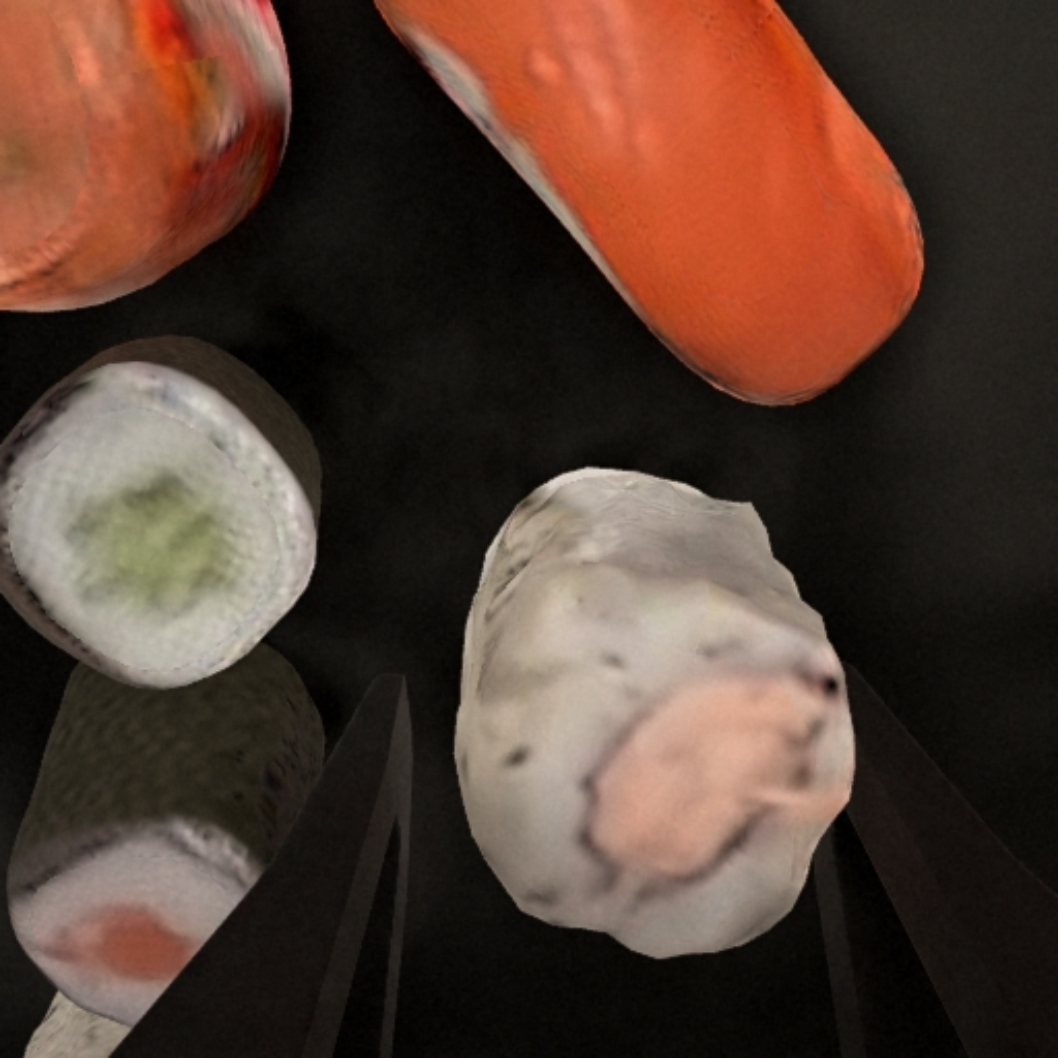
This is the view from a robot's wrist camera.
Q1. Is the sushi roll at (616,600)'s width bigger than 0.65 in? (Y/N)
A1. Y.

Q2. distance the salmon nigiri at (825,238) and the sushi roll at (616,600)
[inches]
A2. 1.4

